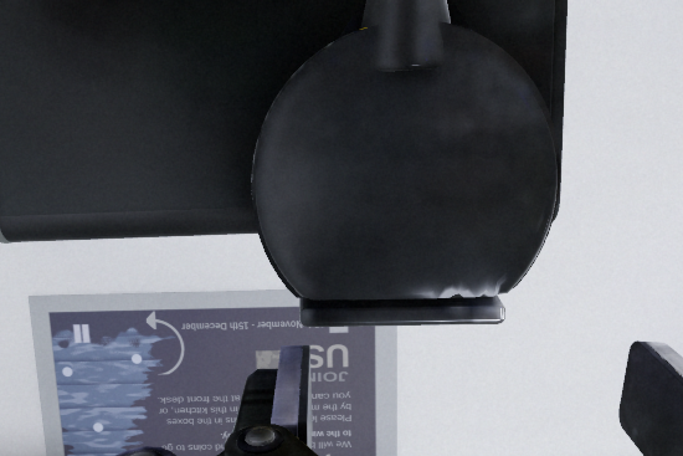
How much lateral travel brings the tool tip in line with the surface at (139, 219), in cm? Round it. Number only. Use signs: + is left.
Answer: 9
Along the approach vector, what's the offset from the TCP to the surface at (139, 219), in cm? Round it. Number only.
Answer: 6
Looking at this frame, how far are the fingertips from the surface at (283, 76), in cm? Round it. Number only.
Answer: 10
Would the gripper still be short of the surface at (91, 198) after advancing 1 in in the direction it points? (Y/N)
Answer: Y
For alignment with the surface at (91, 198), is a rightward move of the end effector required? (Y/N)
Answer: N
